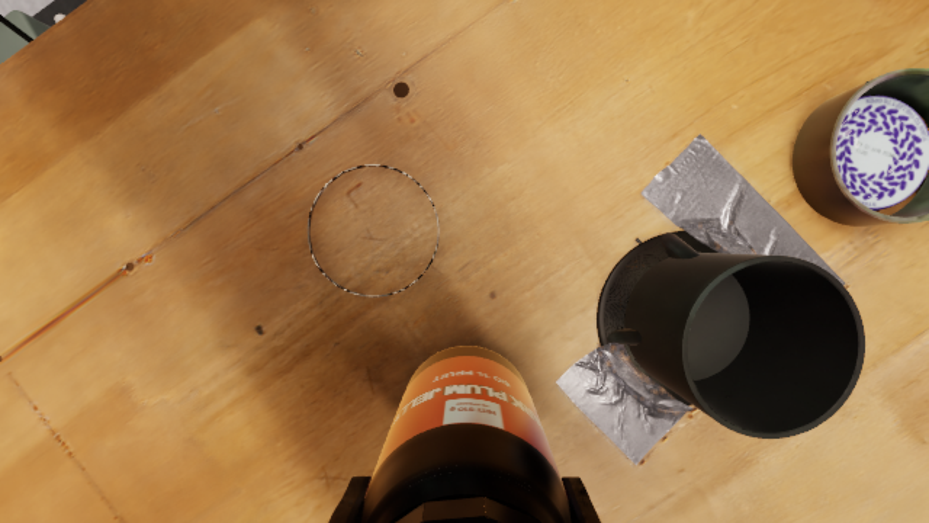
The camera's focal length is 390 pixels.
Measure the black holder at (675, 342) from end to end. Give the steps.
Real size ≈ 16.5 cm
Edges: (605, 434), (801, 238)
Apparent size = √((801 - 605)² + (434 - 238)²) = 277 px
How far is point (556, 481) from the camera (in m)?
0.126
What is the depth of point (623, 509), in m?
0.238
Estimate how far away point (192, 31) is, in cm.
23.1
